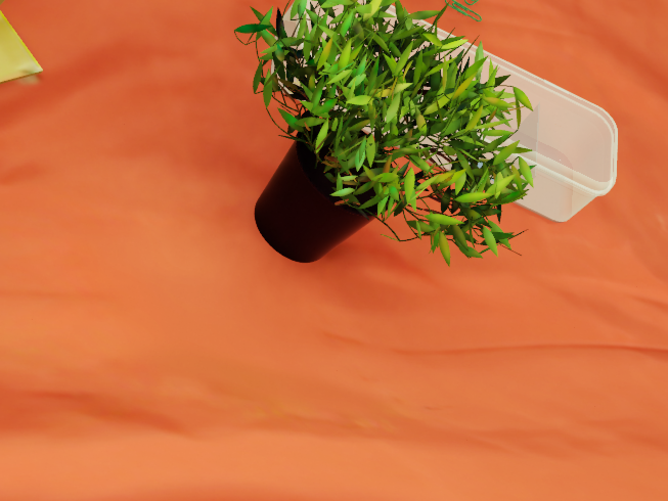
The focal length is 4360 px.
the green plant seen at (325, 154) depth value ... 3.2 m.
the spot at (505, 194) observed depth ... 3.1 m.
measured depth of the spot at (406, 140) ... 3.1 m.
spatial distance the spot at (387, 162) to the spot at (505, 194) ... 0.1 m.
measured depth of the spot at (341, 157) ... 3.1 m.
